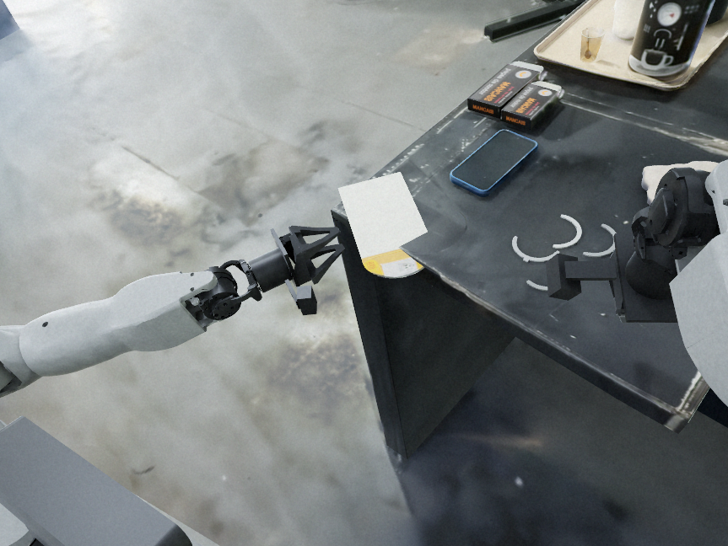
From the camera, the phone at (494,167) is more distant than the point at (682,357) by 257 mm.
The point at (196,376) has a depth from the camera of 2021 mm.
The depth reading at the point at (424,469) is 1663 mm.
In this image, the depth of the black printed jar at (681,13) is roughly 890 mm.
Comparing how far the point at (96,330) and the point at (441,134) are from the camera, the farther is the point at (441,134).
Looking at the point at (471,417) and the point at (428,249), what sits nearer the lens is the point at (428,249).
